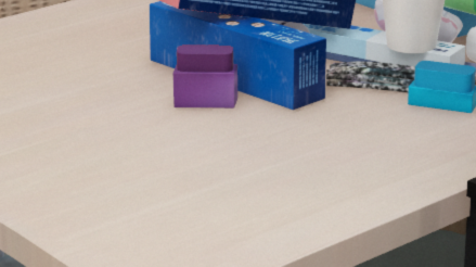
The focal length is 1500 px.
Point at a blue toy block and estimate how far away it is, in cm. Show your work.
Position in the image: (433, 87)
Edges: (441, 109), (447, 63)
Apparent span = sqrt((447 - 441)**2 + (109 - 63)**2) = 46 px
Actual span ~ 4.7 cm
Depth = focal length * actual span / apparent span = 1500 * 4.7 / 46 = 153.3 cm
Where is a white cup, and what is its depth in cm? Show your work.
Position in the image: (413, 1)
Edges: (383, 6), (443, 6)
Apparent span = 443 - 383 = 60 px
Actual span ~ 6.2 cm
Depth = focal length * actual span / apparent span = 1500 * 6.2 / 60 = 155.0 cm
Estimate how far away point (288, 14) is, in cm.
159.1
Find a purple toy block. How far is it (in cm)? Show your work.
Position in the image: (193, 75)
Edges: (173, 76), (237, 76)
Apparent span = 237 - 173 = 64 px
Actual span ~ 6.4 cm
Depth = focal length * actual span / apparent span = 1500 * 6.4 / 64 = 150.0 cm
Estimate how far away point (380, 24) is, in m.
1.638
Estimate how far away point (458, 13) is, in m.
1.701
